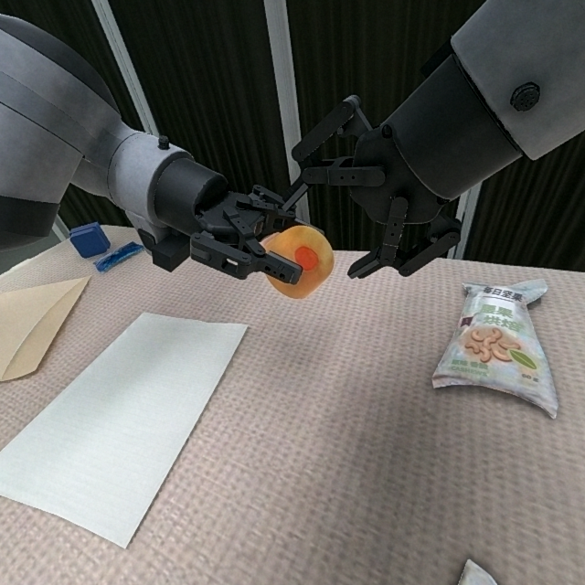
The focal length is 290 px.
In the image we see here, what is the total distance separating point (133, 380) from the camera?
1.375 ft

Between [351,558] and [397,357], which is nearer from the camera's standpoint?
[351,558]

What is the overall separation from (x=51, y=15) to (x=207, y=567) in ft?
4.396

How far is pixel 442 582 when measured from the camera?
0.224 meters

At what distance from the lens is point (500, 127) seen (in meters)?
0.161

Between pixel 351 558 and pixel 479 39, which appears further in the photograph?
pixel 351 558

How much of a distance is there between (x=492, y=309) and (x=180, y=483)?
425 millimetres

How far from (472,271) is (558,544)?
0.366m

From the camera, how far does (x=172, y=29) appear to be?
860 millimetres

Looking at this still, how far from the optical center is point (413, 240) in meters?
1.067

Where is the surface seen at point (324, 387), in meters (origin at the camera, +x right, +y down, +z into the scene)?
(0.040, 0.119, 0.368)

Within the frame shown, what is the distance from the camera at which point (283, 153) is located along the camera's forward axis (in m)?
1.011

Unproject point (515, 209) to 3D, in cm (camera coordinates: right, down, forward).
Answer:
(61.4, -22.7, 80.8)

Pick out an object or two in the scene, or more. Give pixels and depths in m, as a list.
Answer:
- blue cube [95,239]: 0.736 m
- orange pudding cup [301,249]: 0.286 m
- cream paper [18,318]: 0.587 m

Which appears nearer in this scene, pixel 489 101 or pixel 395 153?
pixel 489 101

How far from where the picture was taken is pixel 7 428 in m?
0.392

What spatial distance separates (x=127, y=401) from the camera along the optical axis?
0.393m

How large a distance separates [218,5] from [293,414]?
1051 mm
